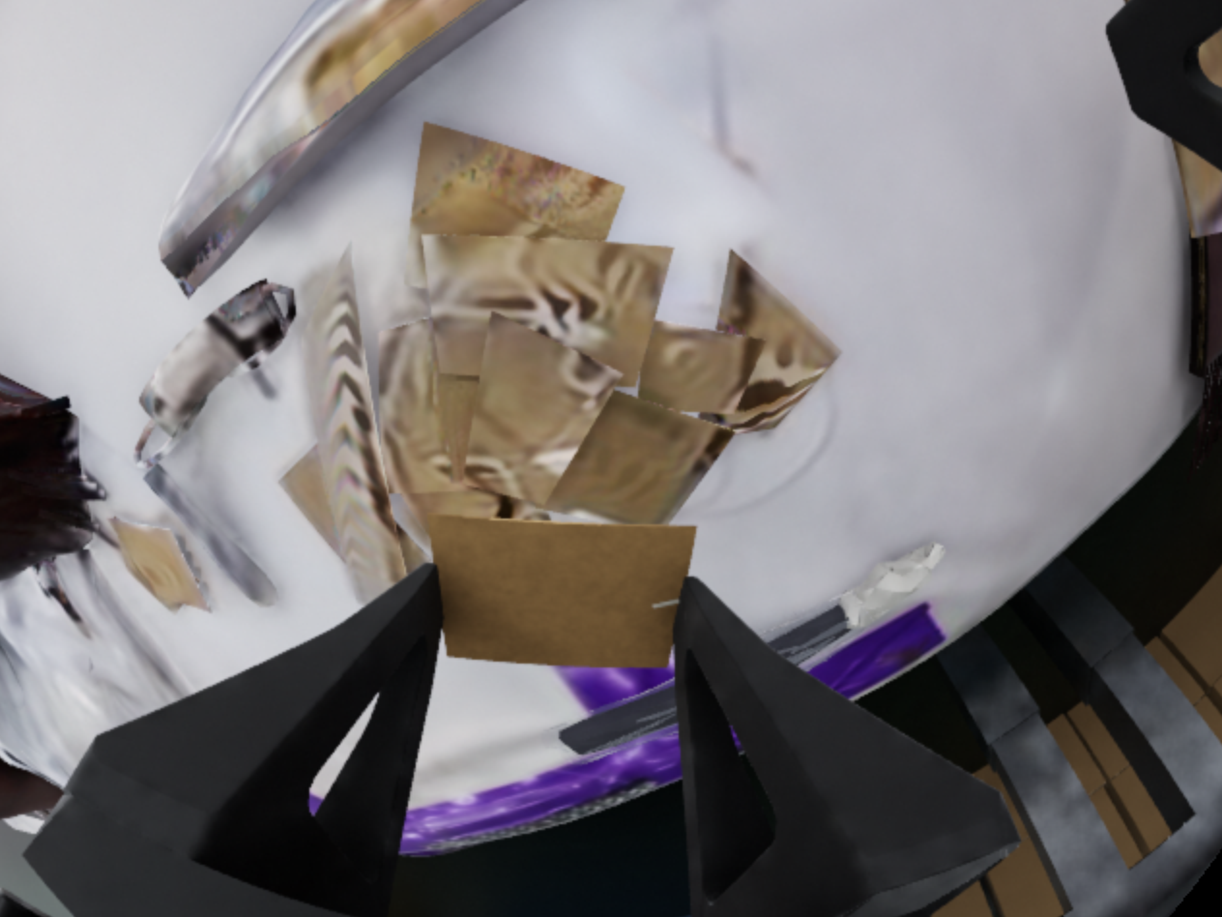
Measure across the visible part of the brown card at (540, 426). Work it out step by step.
Real size: about 3.8 cm
Endpoints: (475, 395), (579, 445)
Size in the image = sqrt((579 - 475)^2 + (445 - 395)^2) = 115 px
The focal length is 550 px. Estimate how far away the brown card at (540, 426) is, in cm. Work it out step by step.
Distance from the camera = focal length * real size / size in the image = 550 * 3.8 / 115 = 18.2 cm
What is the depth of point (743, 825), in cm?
7.0
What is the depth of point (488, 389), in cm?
17.3
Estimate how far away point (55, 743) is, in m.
0.198
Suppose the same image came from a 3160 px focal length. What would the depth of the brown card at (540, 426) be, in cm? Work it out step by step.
Distance from the camera = focal length * real size / size in the image = 3160 * 3.8 / 115 = 104.4 cm
